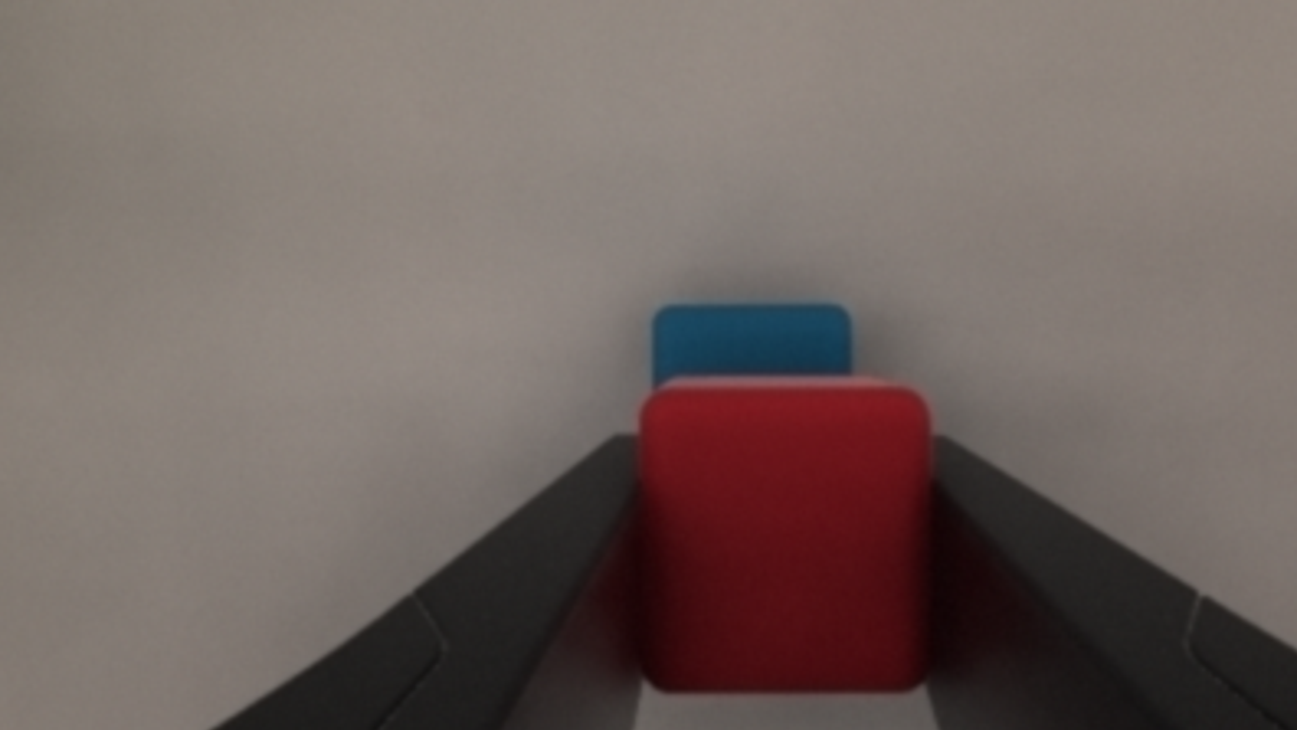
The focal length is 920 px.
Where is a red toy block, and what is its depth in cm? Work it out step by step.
Pixel: (758, 607)
Edges: (786, 376), (786, 693)
Span in the image = 693 - 376 = 317 px
Actual span ≈ 2.7 cm
Depth = focal length × actual span / span in the image = 920 × 2.7 / 317 = 7.8 cm
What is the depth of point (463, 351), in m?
0.145
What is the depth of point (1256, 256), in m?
0.144
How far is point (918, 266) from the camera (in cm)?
14.4
